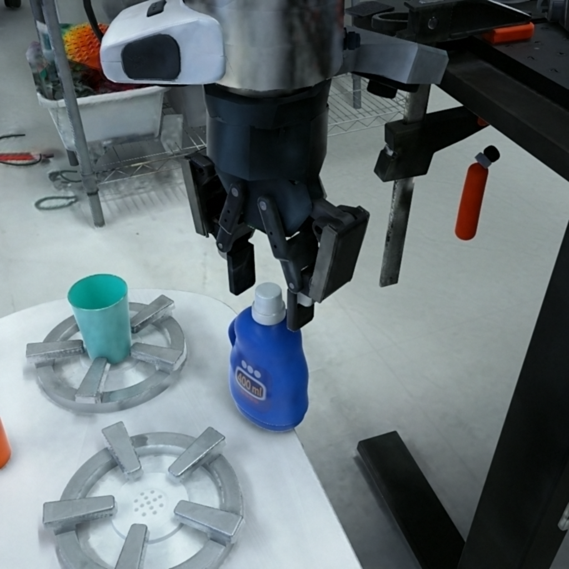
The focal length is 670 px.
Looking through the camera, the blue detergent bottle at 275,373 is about 50.2 cm away.
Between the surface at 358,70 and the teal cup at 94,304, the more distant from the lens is the teal cup at 94,304.
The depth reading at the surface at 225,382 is 58.8 cm.
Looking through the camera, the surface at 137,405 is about 56.6 cm away.
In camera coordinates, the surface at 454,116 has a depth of 52.7 cm.
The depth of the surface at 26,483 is 50.6 cm.
